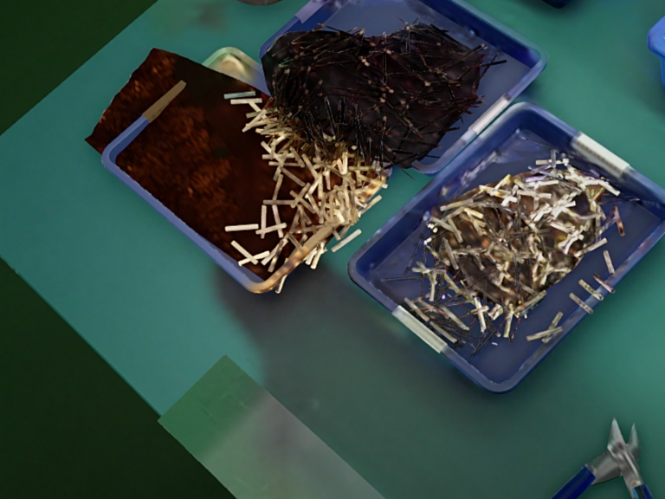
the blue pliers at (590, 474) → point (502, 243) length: 19 centimetres.
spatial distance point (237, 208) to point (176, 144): 9 centimetres.
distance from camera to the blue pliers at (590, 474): 76 centimetres.
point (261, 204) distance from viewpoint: 90 centimetres.
